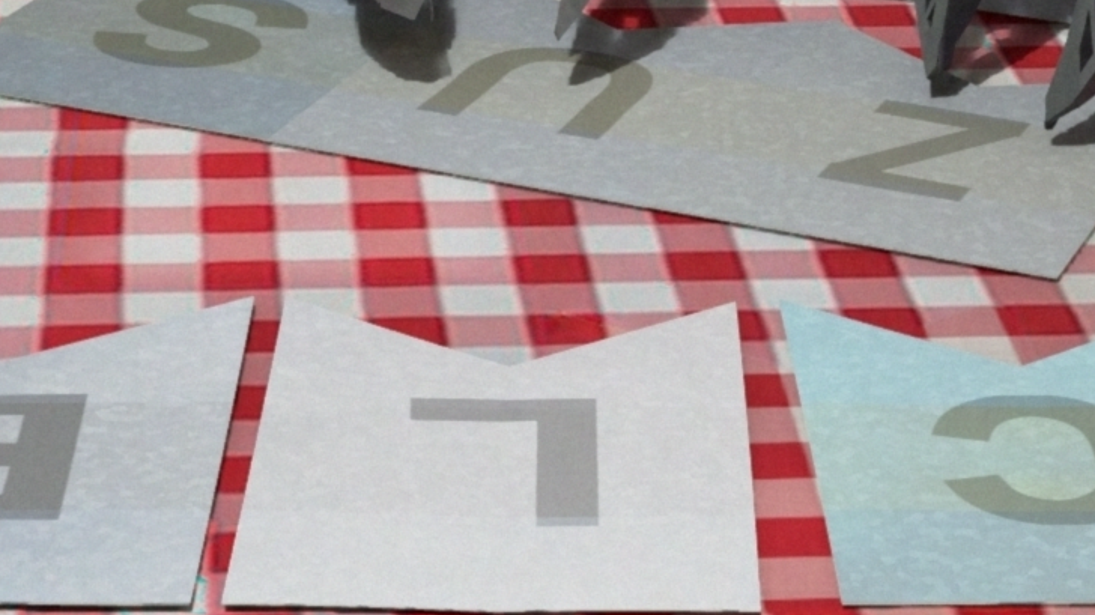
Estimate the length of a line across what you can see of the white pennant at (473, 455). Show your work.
Actual size ≈ 11.5 cm
Opposite edges: (254, 452), (750, 459)
Apparent size = √((750 − 254)² + (459 − 452)²) = 496 px
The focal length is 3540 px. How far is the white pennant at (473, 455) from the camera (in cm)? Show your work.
Depth = focal length × actual size ÷ apparent size = 3540 × 11.5 ÷ 496 = 82.1 cm
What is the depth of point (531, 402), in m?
0.847
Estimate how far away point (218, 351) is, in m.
0.868
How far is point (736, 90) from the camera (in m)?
1.031
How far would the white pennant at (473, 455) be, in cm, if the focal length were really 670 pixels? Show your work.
Depth = focal length × actual size ÷ apparent size = 670 × 11.5 ÷ 496 = 15.5 cm
